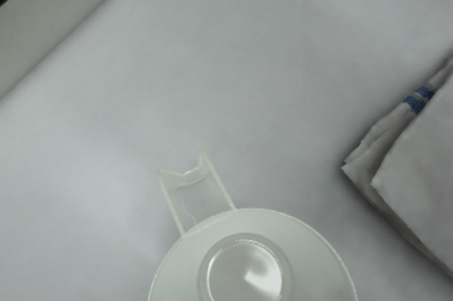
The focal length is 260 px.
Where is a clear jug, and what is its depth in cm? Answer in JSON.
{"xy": [273, 292], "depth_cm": 18.1}
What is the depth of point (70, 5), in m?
0.213
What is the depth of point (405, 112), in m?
0.197
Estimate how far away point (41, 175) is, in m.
0.200
